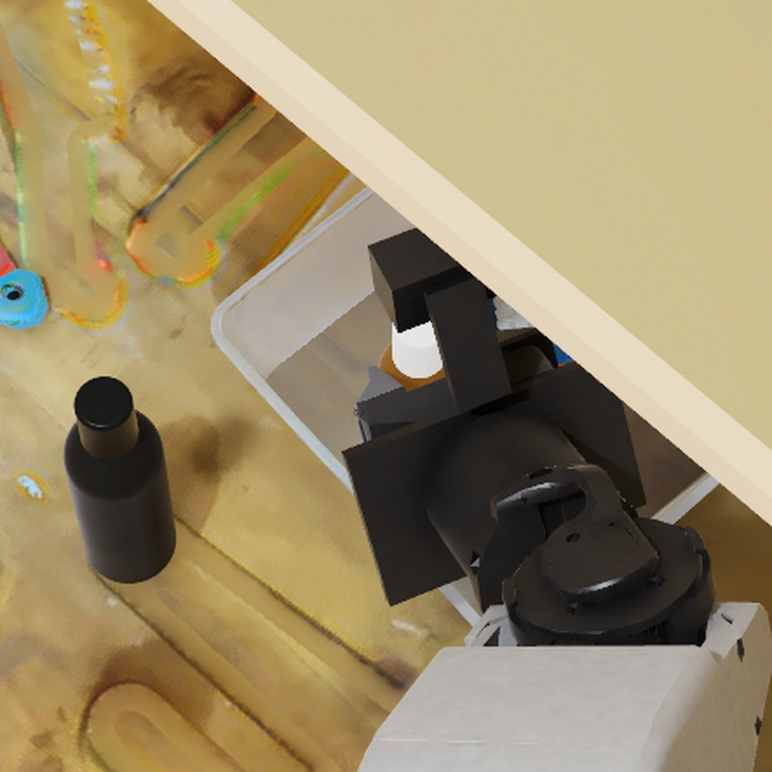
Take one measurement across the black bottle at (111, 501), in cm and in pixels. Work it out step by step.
Real size ~ 3.5 cm
Opposite edges: (75, 509), (168, 489)
Size in the image = sqrt((168 - 75)**2 + (509 - 489)**2) = 95 px
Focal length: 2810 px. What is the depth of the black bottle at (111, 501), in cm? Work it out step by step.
Distance = focal length * real size / size in the image = 2810 * 3.5 / 95 = 103.5 cm
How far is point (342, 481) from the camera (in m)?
1.081
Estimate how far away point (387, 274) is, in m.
0.951
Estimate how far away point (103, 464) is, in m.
1.014
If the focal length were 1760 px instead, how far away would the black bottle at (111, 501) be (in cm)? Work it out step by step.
Distance = focal length * real size / size in the image = 1760 * 3.5 / 95 = 64.8 cm
